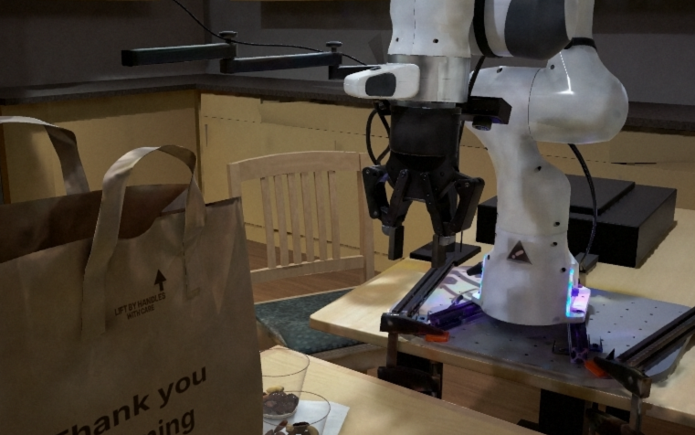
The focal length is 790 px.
The depth of the spot at x=94, y=273 is 0.601 meters.
Between the spot at x=626, y=209 and the spot at x=447, y=145, the nearer to the camera turns out to be the spot at x=447, y=145.
The range from the camera to the spot at x=395, y=249 is 0.891 meters.
Of the spot at x=37, y=399 and the spot at x=310, y=333, the camera is farther from the spot at x=310, y=333.
The spot at x=173, y=229 and the spot at x=310, y=333 are 1.532 meters apart.
